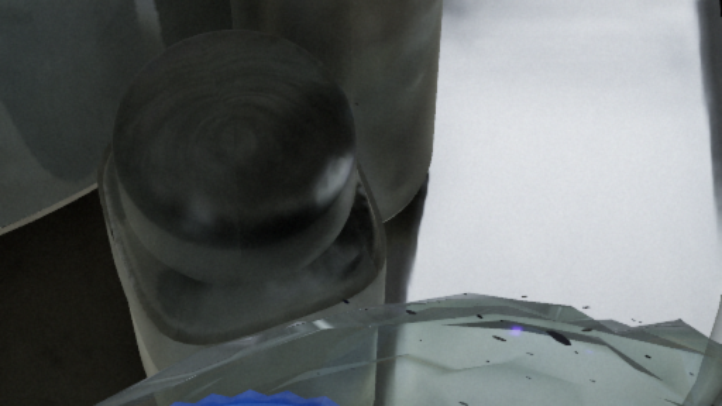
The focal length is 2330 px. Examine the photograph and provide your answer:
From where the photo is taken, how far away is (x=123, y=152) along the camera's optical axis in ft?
1.15

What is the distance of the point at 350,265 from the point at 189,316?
27 mm

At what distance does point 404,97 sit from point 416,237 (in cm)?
5.6

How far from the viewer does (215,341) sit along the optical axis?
14.62 inches

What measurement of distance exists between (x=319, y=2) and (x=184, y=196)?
4.1cm

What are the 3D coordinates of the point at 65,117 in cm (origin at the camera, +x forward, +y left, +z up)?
(40.0, 5.1, 1.5)

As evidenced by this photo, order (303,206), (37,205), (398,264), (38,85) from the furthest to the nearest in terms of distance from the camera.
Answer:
(398,264) → (37,205) → (38,85) → (303,206)

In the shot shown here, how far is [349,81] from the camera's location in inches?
15.49

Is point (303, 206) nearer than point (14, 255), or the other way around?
point (303, 206)

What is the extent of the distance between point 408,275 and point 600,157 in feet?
0.15

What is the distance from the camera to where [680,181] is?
18.33 inches

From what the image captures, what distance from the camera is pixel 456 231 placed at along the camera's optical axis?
46.1 centimetres

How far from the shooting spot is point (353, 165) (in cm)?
35.3

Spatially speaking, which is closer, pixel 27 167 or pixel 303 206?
pixel 303 206

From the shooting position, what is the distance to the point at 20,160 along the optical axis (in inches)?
15.93

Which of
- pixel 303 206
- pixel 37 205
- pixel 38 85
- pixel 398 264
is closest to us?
pixel 303 206

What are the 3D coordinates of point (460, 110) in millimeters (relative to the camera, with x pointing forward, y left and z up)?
(472, -20, 19)

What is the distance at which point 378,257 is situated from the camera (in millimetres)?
376

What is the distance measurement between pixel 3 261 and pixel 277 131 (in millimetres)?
123

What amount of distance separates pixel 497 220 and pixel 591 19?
5.0cm

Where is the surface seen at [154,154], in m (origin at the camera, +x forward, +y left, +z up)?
(0.351, 0.031, 0.007)

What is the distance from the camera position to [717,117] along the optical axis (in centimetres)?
47.1

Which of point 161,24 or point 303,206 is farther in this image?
point 161,24
